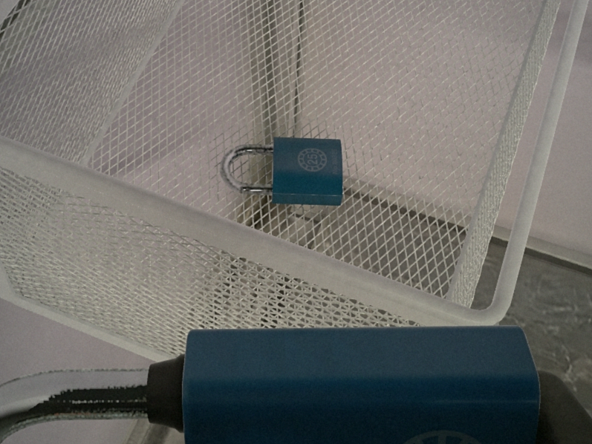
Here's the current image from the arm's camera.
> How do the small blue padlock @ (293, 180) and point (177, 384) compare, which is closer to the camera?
point (177, 384)
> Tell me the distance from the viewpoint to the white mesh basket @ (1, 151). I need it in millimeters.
188
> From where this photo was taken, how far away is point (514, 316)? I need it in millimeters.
595
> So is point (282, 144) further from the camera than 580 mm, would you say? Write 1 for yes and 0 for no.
0
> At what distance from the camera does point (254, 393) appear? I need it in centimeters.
8.1
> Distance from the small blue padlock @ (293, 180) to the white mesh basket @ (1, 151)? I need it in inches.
4.8
